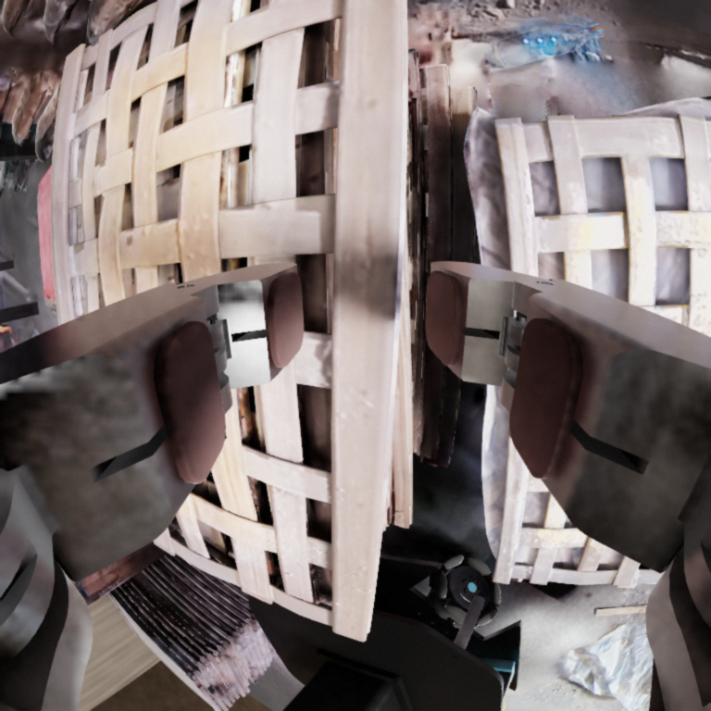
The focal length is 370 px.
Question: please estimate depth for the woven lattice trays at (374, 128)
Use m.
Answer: 0.144 m

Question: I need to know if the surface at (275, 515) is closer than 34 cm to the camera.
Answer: yes

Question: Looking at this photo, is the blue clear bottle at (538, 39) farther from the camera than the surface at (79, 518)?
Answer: yes

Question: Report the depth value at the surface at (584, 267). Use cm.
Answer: 27.3 cm

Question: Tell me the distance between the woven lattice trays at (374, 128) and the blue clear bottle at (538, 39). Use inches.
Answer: 17.4 in

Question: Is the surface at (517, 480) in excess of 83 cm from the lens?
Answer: no

